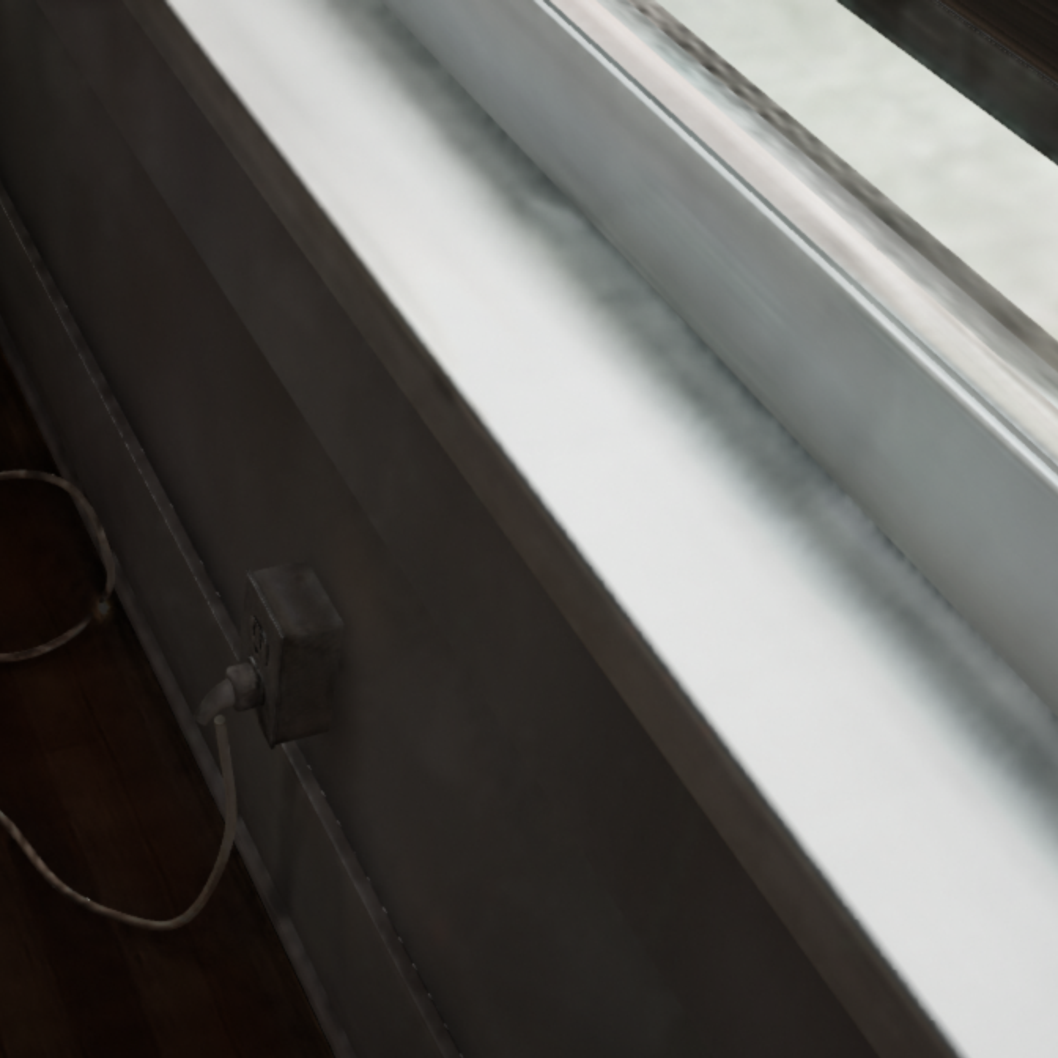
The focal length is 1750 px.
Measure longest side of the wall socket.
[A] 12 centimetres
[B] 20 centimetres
A
